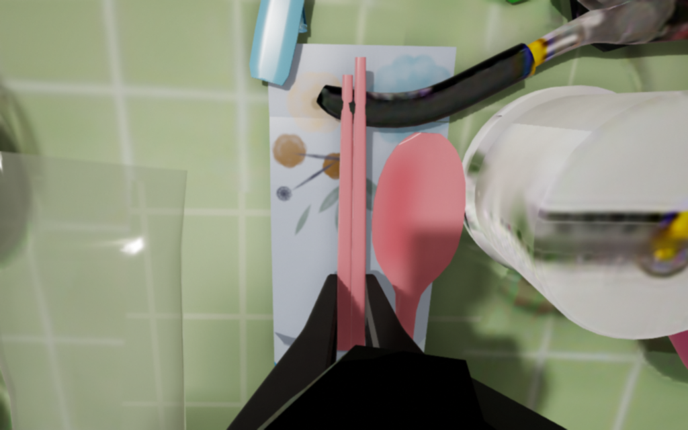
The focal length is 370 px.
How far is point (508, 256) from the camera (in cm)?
11.0
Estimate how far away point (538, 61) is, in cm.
11.1
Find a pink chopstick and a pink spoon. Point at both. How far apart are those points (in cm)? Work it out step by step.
Pink chopstick: at (342, 332), depth ≈ 13.8 cm
Pink spoon: at (436, 195), depth ≈ 12.9 cm
Gap across the image ≈ 6.1 cm
Depth gap = 13.8 - 12.9 = 0.9 cm
Total distance = √(gap across the image² + depth gap²) = √(6.1² + 0.9²) = 6.2 cm
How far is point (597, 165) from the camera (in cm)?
8.1
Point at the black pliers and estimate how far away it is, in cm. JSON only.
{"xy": [510, 71], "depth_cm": 10.9}
